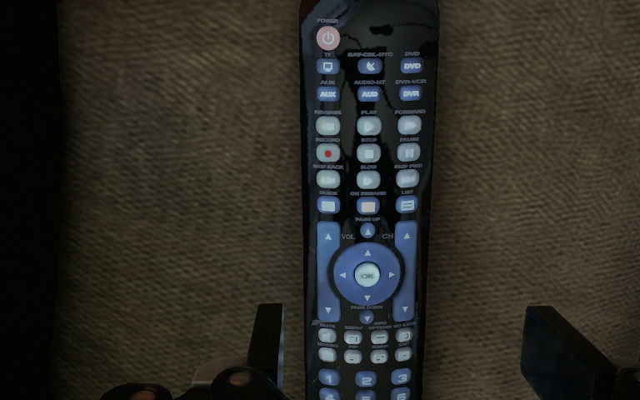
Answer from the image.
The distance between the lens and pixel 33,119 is nineteen centimetres.
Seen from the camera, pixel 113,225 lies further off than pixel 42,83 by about four centimetres.
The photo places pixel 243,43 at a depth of twenty-one centimetres.
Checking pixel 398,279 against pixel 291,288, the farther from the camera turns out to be pixel 291,288.
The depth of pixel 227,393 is eleven centimetres.
